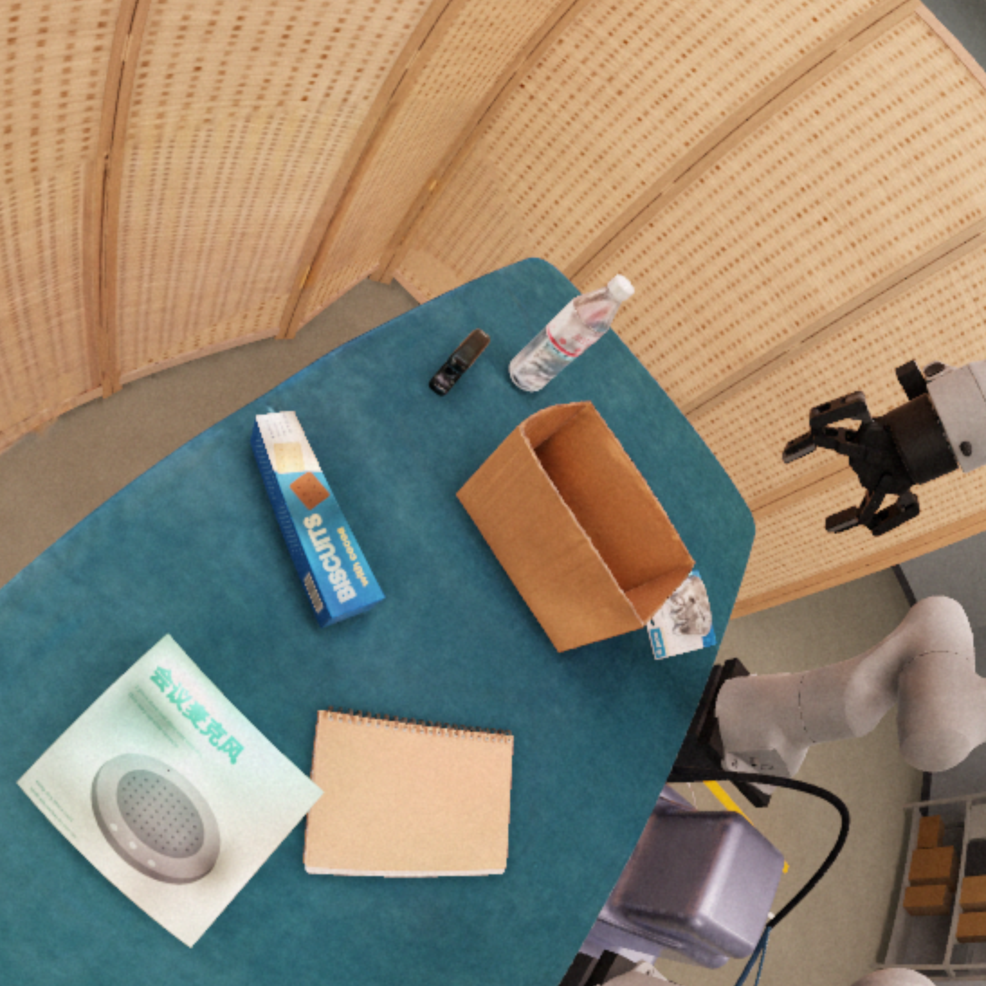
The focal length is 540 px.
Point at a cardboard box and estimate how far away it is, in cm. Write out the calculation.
Position in the image: (572, 539)
Opposite edges: (513, 430), (641, 627)
Apparent size = √((641 - 513)² + (627 - 430)²) = 235 px
Actual size ≈ 24.1 cm
Distance from the camera = focal length × actual size / apparent size = 540 × 24.1 / 235 = 55.4 cm
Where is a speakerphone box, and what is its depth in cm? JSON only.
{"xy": [190, 781], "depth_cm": 31.1}
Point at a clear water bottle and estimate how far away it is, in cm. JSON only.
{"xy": [538, 370], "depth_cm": 72.0}
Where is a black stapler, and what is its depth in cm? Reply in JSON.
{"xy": [458, 359], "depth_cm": 63.3}
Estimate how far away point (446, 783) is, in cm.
50.9
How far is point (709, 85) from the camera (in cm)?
84.2
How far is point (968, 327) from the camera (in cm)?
86.7
